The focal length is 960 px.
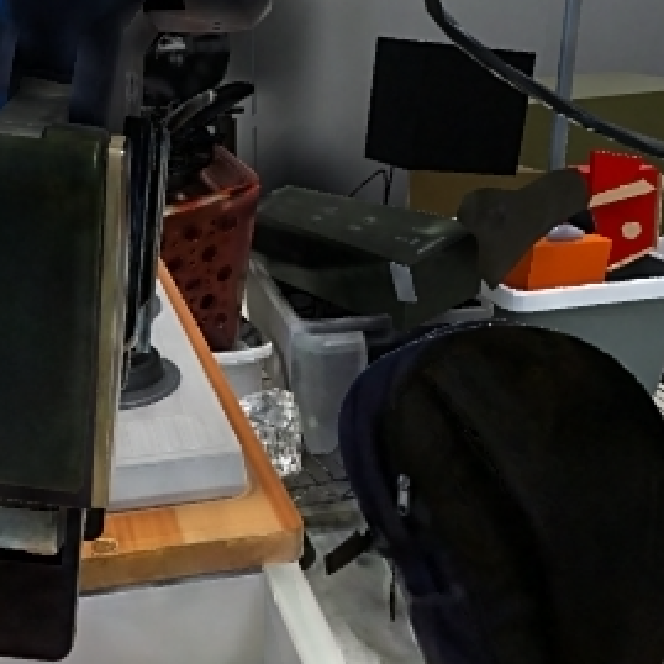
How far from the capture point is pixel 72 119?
150 mm

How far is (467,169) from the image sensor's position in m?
1.695

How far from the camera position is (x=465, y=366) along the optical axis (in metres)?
0.973

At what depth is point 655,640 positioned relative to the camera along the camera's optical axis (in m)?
0.919

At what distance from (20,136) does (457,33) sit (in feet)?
0.799

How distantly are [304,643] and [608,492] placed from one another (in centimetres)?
71.0

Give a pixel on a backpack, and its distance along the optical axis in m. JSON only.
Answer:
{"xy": [485, 457], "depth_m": 0.978}

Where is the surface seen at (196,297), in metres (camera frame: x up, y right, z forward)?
(0.042, -0.168, 1.173)

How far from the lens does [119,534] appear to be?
287mm

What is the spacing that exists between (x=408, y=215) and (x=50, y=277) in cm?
117.5

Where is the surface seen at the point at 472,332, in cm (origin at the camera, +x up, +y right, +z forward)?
(-0.1, 13.5, 98.3)

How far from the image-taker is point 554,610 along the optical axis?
0.956 metres

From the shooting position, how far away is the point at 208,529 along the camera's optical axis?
0.292 m

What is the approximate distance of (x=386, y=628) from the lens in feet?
3.696
